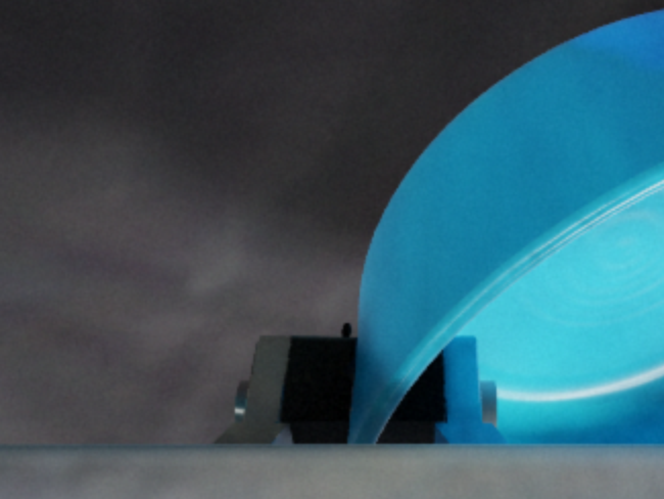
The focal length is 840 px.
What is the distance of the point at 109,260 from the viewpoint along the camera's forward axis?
7.39 inches

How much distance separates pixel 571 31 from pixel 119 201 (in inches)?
3.84

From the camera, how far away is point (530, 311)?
154 mm

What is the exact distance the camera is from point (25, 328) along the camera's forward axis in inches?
7.78

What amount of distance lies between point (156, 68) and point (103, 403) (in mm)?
98

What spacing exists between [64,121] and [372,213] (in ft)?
0.217

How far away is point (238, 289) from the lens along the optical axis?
0.199m

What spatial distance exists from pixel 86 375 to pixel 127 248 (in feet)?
0.141

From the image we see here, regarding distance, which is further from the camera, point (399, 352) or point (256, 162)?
point (256, 162)

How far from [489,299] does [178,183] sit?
0.349 feet

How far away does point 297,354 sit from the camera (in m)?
0.121

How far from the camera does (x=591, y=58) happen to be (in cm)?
10.3

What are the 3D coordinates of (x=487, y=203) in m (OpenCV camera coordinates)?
(0.018, -0.005, 0.094)

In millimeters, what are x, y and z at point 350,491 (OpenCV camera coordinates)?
(2, 19, 66)

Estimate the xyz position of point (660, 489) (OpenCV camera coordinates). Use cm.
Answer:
(2.6, 1.9, 6.3)

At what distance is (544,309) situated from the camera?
0.154 meters

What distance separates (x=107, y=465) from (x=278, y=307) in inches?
5.36

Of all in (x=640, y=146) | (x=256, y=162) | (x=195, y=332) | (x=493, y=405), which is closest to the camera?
(x=640, y=146)

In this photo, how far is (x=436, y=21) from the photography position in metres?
0.160

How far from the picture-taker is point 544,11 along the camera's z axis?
6.34 inches

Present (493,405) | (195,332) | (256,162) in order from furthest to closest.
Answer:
(195,332), (256,162), (493,405)

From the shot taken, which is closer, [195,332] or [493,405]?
[493,405]
